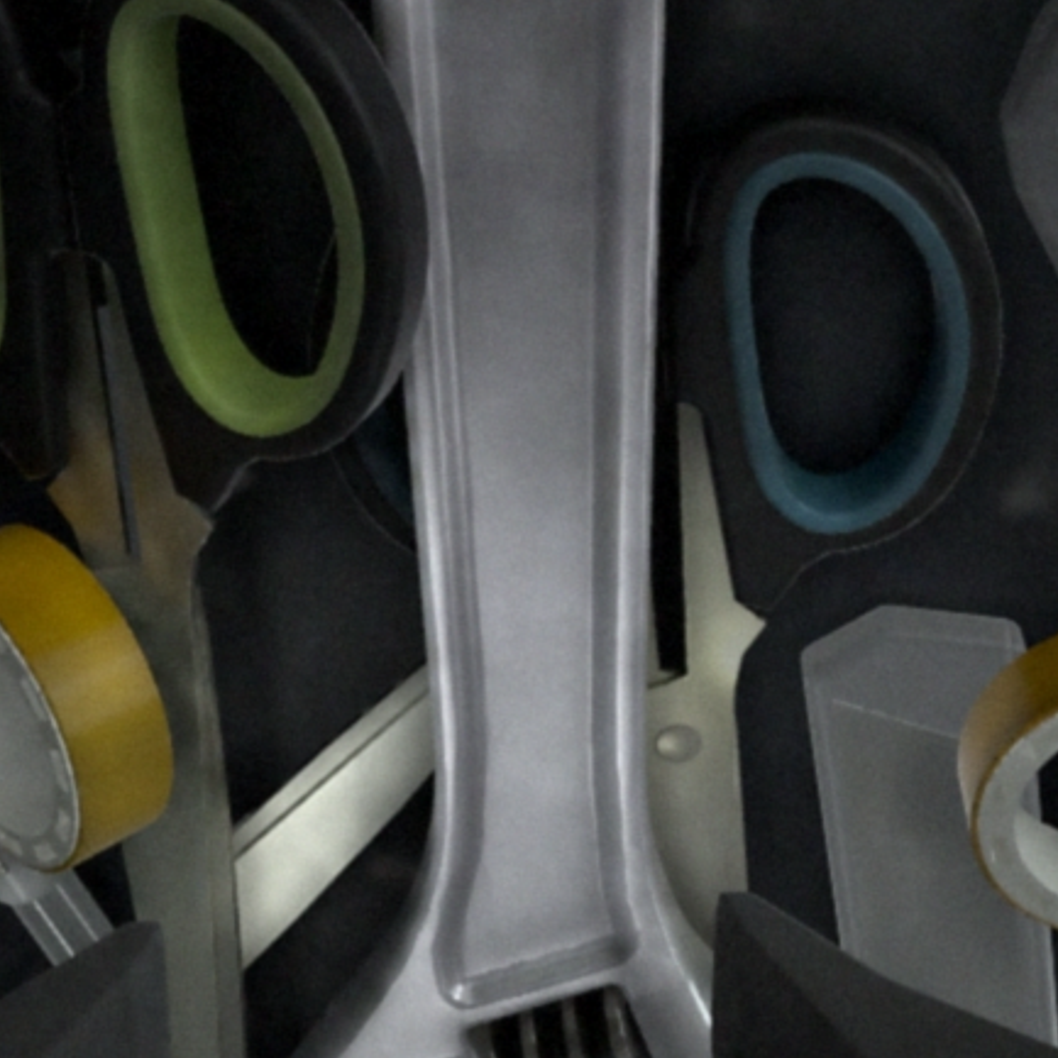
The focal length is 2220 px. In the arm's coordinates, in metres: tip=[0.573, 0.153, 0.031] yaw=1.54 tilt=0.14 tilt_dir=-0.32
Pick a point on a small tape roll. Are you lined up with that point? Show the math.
Small tape roll: pixel (45, 778)
Spot straight below the gripper: (466, 640)
Gap right in the image ≈ -0.046 m
Gap up in the image ≈ -0.023 m
Image right, in the arm's axes = (cos(yaw), sin(yaw)) = (cos(1.54), sin(1.54)) = (0.031, 1.000)
Image up, in the arm's axes = (-sin(yaw), cos(yaw)) = (-1.000, 0.031)
Move = gap right × image right + gap up × image up = -0.046 × (0.031, 1.000) + (-0.023) × (-1.000, 0.031) = (0.022, -0.047) m
Target = tip + move = (0.573, 0.153) + (0.022, -0.047) = (0.595, 0.106) m
Length of the move = √(0.022² + (-0.047)²) = 0.052 m
Lined up (within 0.02 m)? 0.052 ≥ 0.02, so no
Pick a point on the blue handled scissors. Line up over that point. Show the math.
Blue handled scissors: pixel (734, 563)
Spot straight below the gripper: (466, 640)
Gap right in the image ≈ 0.028 m
Gap up in the image ≈ 0.002 m
Image right, in the arm's axes = (cos(yaw), sin(yaw)) = (cos(1.54), sin(1.54)) = (0.031, 1.000)
Image up, in the arm's axes = (-sin(yaw), cos(yaw)) = (-1.000, 0.031)
Move = gap right × image right + gap up × image up = 0.028 × (0.031, 1.000) + 0.002 × (-1.000, 0.031) = (-0.001, 0.028) m
Target = tip + move = (0.573, 0.153) + (-0.001, 0.028) = (0.572, 0.181) m
Length of the move = √((-0.001)² + 0.028²) = 0.028 m
Lined up already (within 0.02 m)? 0.028 ≥ 0.02, so no
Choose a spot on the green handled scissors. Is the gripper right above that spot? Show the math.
Green handled scissors: pixel (133, 182)
Spot straight below the gripper: (466, 640)
Gap right in the image ≈ -0.030 m
Gap up in the image ≈ 0.049 m
Image right, in the arm's axes = (cos(yaw), sin(yaw)) = (cos(1.54), sin(1.54)) = (0.031, 1.000)
Image up, in the arm's axes = (-sin(yaw), cos(yaw)) = (-1.000, 0.031)
Move = gap right × image right + gap up × image up = -0.030 × (0.031, 1.000) + 0.049 × (-1.000, 0.031) = (-0.050, -0.028) m
Target = tip + move = (0.573, 0.153) + (-0.050, -0.028) = (0.523, 0.125) m
Length of the move = √((-0.050)² + (-0.028)²) = 0.057 m
Lined up (within 0.02 m)? 0.057 ≥ 0.02, so no
